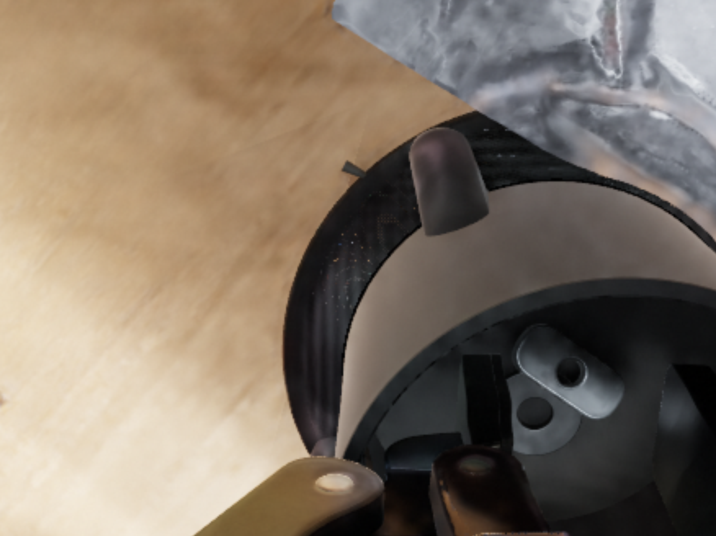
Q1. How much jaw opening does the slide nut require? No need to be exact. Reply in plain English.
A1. Probably around 1 centimetre.

